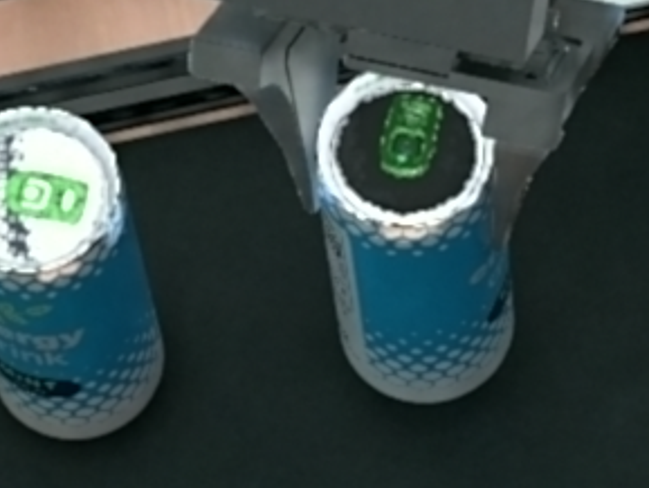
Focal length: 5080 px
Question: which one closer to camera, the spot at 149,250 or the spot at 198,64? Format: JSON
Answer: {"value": "spot at 198,64"}

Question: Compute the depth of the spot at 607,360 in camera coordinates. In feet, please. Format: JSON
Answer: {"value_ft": 5.2}

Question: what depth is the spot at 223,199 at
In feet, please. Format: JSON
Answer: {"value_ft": 5.3}

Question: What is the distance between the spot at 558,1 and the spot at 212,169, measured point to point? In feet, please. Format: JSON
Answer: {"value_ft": 0.7}

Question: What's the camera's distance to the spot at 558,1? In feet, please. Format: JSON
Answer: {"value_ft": 4.7}

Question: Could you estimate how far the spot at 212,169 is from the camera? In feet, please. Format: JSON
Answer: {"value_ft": 5.3}

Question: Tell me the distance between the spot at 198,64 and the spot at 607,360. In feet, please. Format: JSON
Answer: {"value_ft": 0.8}

